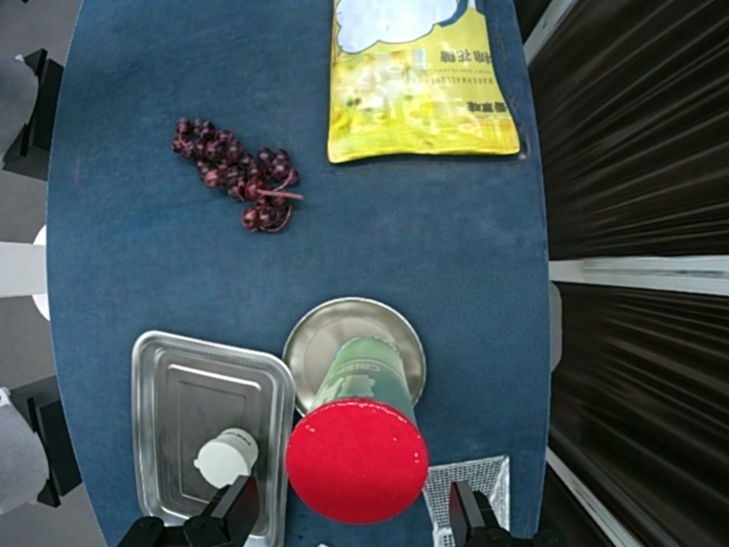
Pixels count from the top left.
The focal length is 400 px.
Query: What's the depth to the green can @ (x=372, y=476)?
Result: 17.5 cm
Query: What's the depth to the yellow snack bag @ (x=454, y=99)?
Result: 33.6 cm
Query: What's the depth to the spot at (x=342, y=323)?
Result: 37.7 cm
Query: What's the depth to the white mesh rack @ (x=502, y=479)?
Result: 34.7 cm
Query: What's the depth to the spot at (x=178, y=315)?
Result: 38.6 cm
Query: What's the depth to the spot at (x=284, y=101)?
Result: 38.1 cm
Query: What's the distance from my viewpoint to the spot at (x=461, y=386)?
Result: 37.4 cm
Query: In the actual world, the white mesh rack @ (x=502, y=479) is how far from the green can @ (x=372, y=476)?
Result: 24.5 cm
